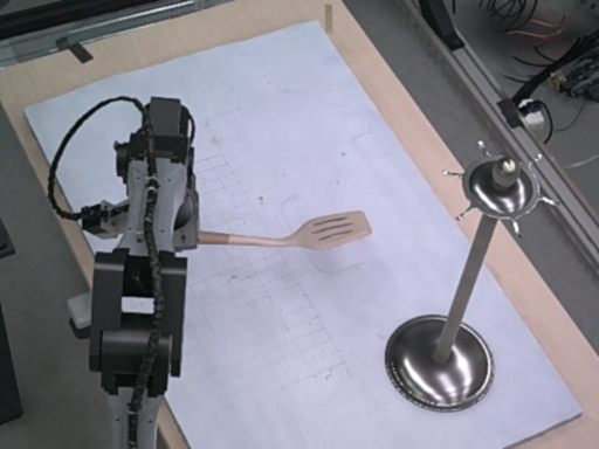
[request] What distance is the slotted spatula near column 359, row 227 from the camera at? Use a full sentence.
[reply] From the lens, the slotted spatula near column 359, row 227 is about 165 centimeters away.
[request] Roughly how far is the slotted spatula near column 359, row 227 from the utensil stand near column 442, row 347 in the actual scene? Use a full sentence.
[reply] Measured in 3D, the distance from the slotted spatula near column 359, row 227 to the utensil stand near column 442, row 347 is 19 centimeters.
[request] Estimate the distance from the camera to the utensil stand near column 442, row 347. Use a full sentence.
[reply] From the lens, the utensil stand near column 442, row 347 is about 163 centimeters away.
